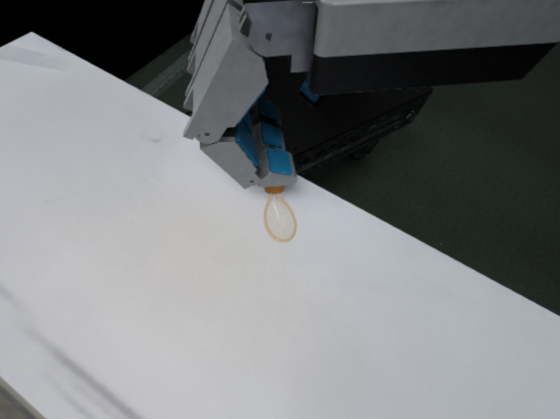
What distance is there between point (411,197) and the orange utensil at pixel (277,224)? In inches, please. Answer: 38.4
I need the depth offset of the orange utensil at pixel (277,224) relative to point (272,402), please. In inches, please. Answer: 2.0
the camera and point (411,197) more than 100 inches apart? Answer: no
